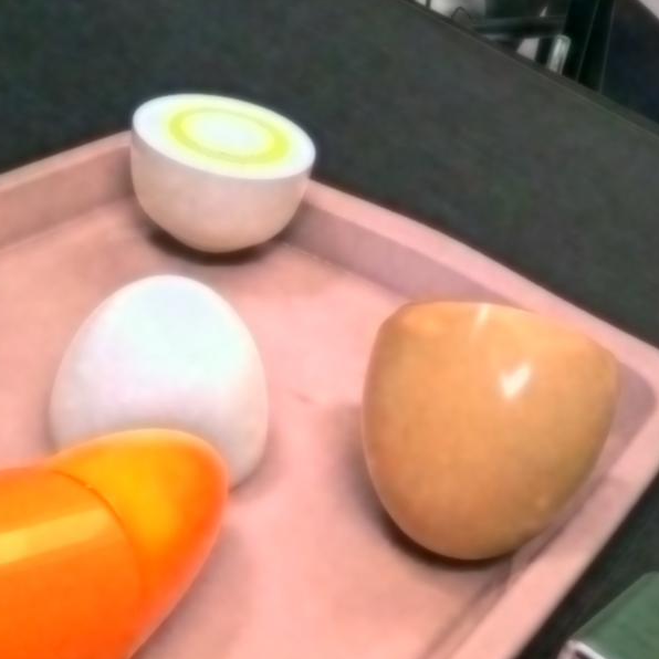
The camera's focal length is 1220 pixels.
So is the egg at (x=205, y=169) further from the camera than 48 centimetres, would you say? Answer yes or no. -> No
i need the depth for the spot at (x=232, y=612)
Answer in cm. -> 18.5
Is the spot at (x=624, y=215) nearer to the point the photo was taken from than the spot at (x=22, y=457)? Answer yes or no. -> No
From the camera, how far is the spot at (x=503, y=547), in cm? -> 19.4
